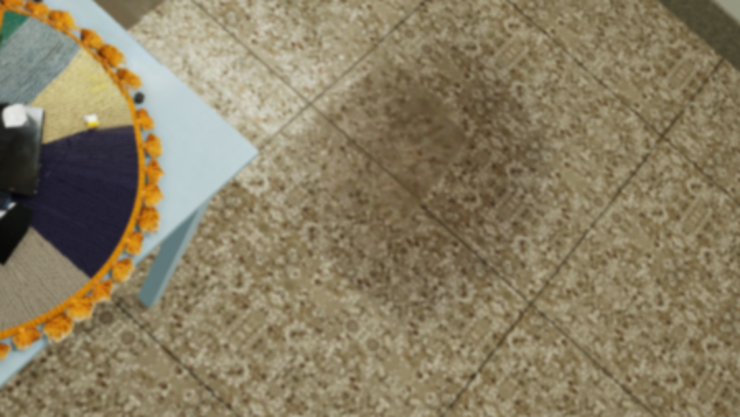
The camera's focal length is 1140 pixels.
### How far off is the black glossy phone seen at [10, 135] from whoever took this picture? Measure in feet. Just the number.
5.6

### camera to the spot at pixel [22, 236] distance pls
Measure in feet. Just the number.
5.4

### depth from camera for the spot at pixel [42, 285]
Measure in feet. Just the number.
5.3

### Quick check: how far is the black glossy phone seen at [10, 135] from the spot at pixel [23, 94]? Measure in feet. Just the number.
0.3

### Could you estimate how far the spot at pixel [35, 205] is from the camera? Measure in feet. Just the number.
5.5

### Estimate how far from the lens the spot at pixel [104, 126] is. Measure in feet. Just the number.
5.8

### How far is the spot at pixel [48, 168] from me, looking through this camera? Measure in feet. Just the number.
5.6

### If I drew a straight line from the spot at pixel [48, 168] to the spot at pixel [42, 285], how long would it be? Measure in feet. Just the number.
0.6

